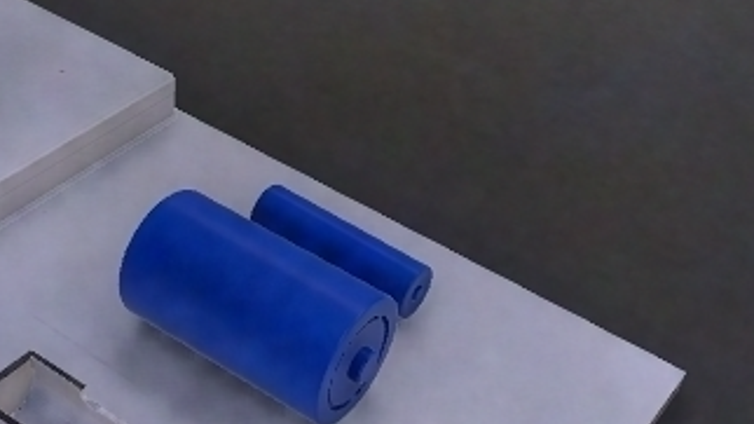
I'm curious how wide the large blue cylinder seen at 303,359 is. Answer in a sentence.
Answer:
I'd put it at 3.3 centimeters.
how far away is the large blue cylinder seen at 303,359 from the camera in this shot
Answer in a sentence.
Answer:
The camera is 25.8 centimeters from the large blue cylinder seen at 303,359.
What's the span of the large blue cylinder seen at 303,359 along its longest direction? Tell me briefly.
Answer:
About 6.4 centimeters.
